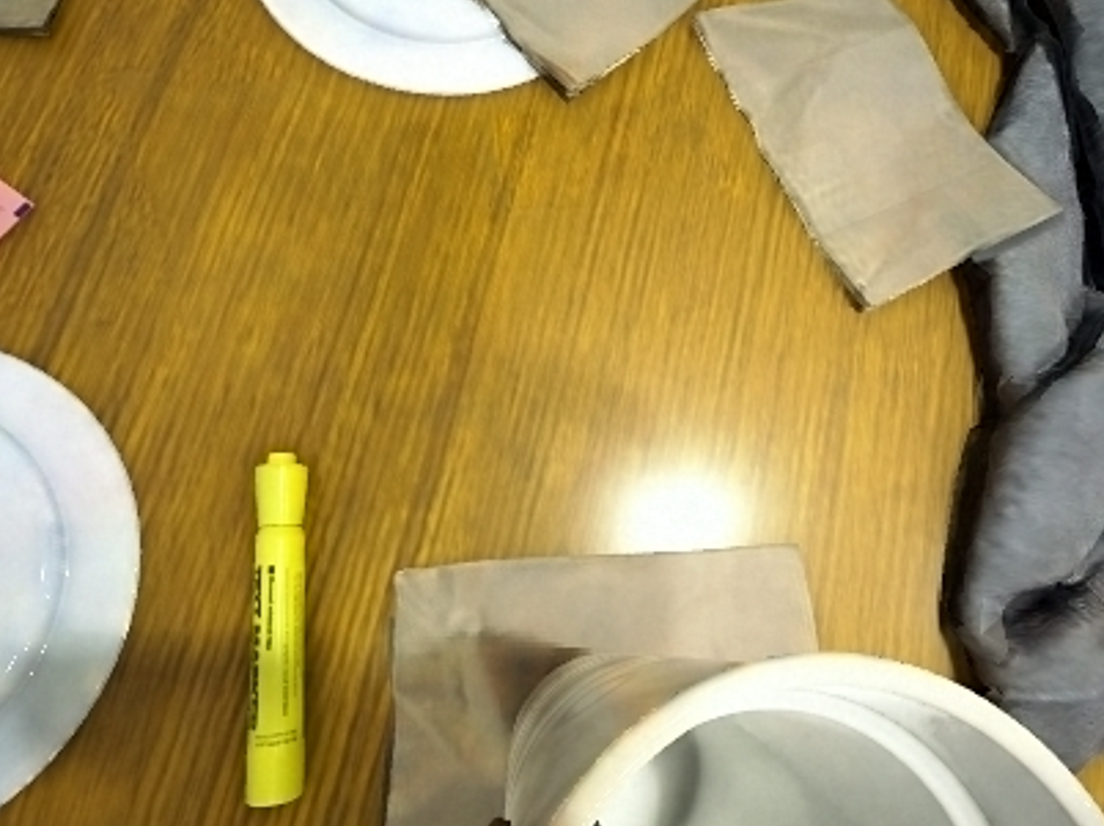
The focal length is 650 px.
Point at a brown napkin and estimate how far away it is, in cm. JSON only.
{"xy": [841, 89], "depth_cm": 31.4}
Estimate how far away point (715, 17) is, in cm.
31.3
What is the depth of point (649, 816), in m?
0.20
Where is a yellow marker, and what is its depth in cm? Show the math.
Position in the image: (278, 695)
Opposite edges: (273, 806), (285, 524)
Apparent span = sqrt((285 - 273)^2 + (806 - 524)^2) = 282 px
True span: about 9.3 cm
Distance = focal length * true span / apparent span = 650 * 9.3 / 282 = 21.4 cm
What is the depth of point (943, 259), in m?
0.29
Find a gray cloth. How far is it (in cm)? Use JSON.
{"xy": [1042, 624], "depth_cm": 24.3}
